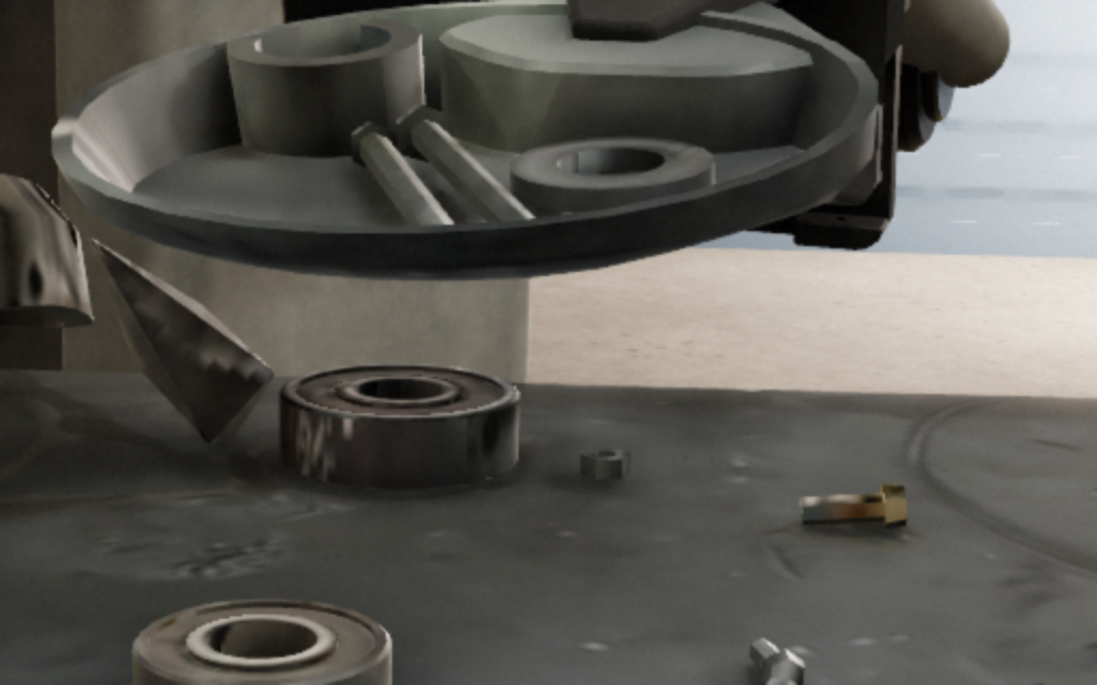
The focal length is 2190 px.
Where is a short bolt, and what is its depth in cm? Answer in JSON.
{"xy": [772, 666], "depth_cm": 30.8}
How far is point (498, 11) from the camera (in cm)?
39.4
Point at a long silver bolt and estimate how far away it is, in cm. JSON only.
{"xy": [414, 208], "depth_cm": 32.1}
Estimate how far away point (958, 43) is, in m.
0.529
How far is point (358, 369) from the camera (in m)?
0.447
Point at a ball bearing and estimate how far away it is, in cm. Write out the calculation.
Location: (384, 448)
Edge pixels: (278, 427), (517, 427)
Size in the image = 517 - 278 = 239 px
Physical size ≈ 4.6 cm
Distance = focal length * physical size / size in the image = 2190 * 4.6 / 239 = 42.2 cm
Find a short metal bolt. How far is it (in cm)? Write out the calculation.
Location: (873, 504)
Edge pixels: (801, 505), (906, 505)
Size in the image = 906 - 801 = 105 px
Physical size ≈ 1.9 cm
Distance = focal length * physical size / size in the image = 2190 * 1.9 / 105 = 39.6 cm
